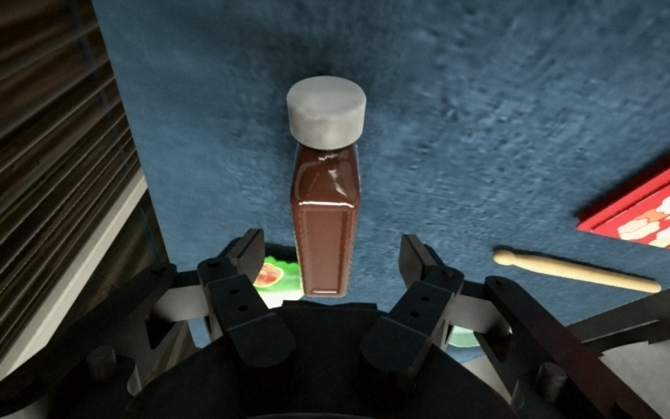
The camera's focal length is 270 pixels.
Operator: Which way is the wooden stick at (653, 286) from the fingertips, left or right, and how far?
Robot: 370 millimetres to the right
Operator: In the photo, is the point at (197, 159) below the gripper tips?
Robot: no
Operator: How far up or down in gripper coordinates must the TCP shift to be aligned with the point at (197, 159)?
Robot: 42 millimetres up
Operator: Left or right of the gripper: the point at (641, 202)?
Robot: right
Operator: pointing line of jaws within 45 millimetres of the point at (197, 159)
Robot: no
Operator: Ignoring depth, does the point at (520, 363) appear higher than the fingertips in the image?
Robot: no
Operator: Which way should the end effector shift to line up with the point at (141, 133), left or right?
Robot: left
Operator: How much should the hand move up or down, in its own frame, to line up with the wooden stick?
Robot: 115 millimetres down
